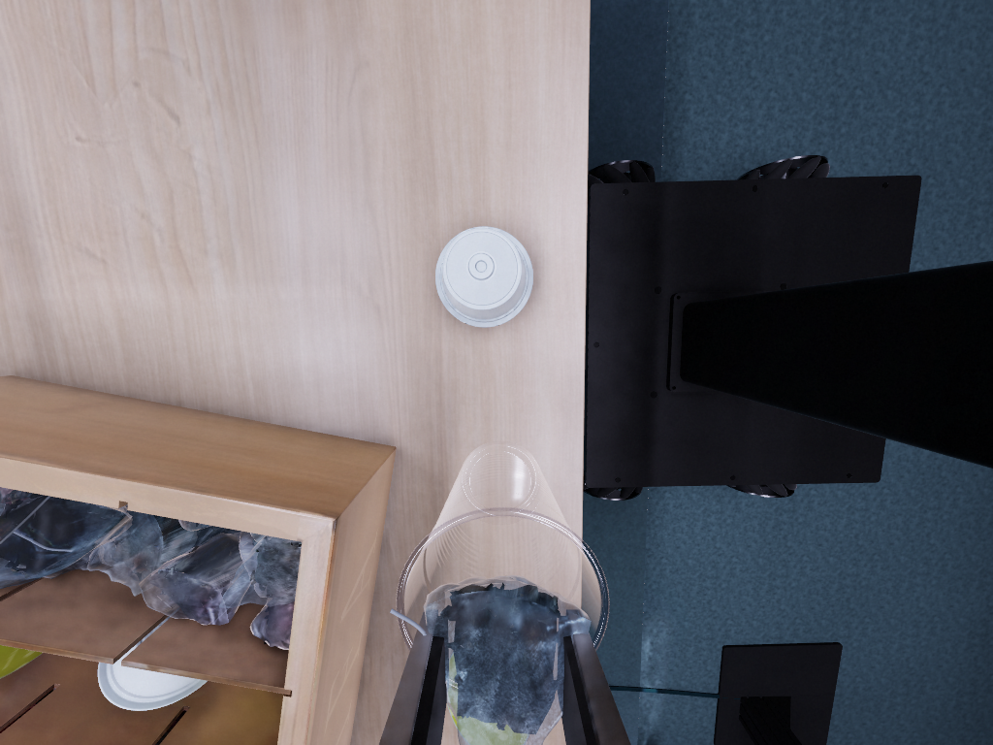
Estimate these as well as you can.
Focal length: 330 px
**Question:** Does the width of the white coffee capsule at pixel (475,270) exceed 0.1 m?
**Answer:** no

**Question:** Could you check which is nearer to the camera, the white coffee capsule at pixel (475,270) or the tea bag at pixel (488,647)? Reply in plain English.
**Answer:** In the comparison between the white coffee capsule at pixel (475,270) and the tea bag at pixel (488,647), the closer to the camera is the tea bag.

